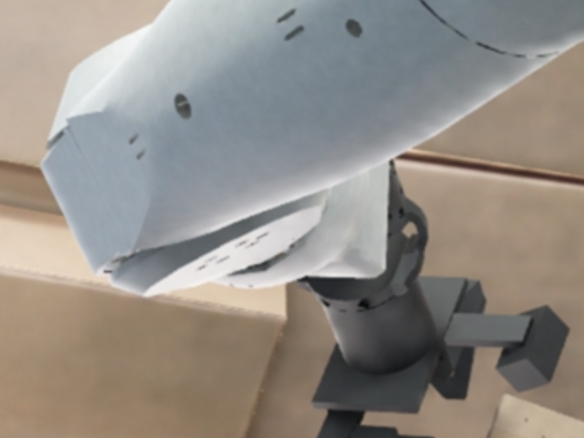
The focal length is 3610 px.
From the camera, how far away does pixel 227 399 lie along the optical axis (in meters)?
2.18

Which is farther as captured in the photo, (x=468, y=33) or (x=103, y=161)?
(x=103, y=161)

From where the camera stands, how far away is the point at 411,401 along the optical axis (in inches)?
81.10

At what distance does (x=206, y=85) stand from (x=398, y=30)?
4.40 inches

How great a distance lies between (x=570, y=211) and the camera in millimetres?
2200

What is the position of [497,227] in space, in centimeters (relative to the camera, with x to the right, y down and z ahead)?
(12.5, 0.5, 220.0)

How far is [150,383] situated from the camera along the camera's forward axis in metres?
2.17

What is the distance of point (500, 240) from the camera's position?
220.7cm

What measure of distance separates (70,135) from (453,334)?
1.867ft

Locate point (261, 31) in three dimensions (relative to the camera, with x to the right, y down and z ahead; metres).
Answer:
(-0.011, -0.072, 1.379)

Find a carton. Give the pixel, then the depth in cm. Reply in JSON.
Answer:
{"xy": [94, 378], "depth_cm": 215.9}

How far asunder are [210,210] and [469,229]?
0.73 m

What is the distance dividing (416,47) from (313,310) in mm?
895

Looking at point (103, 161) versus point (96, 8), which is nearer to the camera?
point (103, 161)

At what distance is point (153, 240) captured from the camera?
59.82 inches

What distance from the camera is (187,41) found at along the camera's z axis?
142.3cm

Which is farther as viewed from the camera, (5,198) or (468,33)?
(5,198)

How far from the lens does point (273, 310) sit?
2.15 metres
